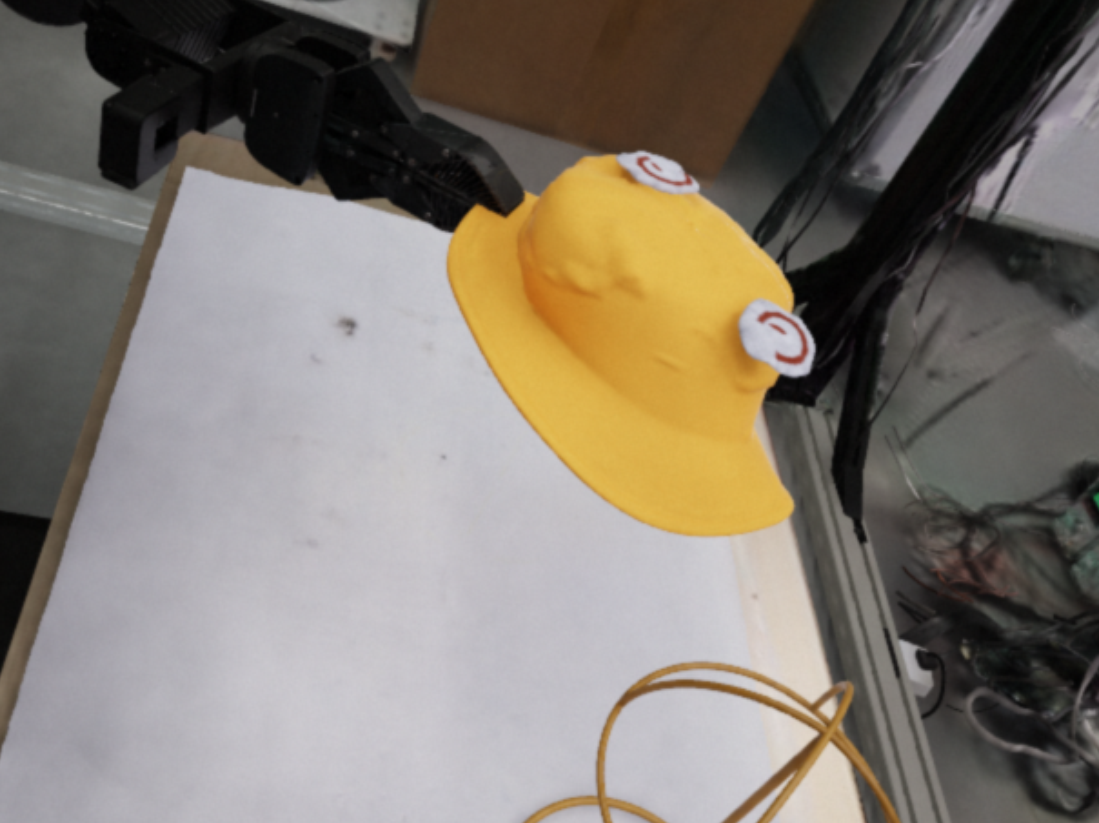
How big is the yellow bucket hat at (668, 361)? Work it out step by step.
Real size ≈ 20.3 cm
Edges: (517, 207), (773, 469)
Apparent size = √((773 − 517)² + (469 − 207)²) = 366 px
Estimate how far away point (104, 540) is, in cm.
79.2
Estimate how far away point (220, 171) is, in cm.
115.2
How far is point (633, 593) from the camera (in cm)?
88.7
